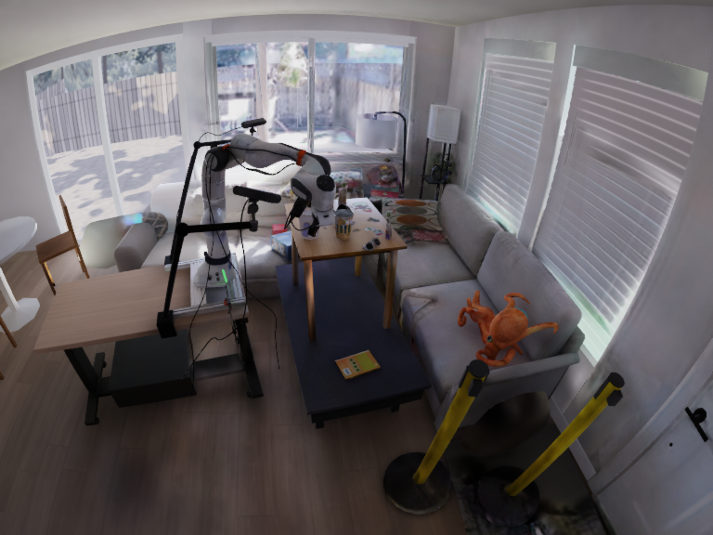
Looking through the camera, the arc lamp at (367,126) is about 2.89 m away.
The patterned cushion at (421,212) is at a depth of 2.92 m.
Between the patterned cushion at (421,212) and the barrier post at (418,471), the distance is 2.00 m.
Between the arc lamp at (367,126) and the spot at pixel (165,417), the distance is 2.60 m.
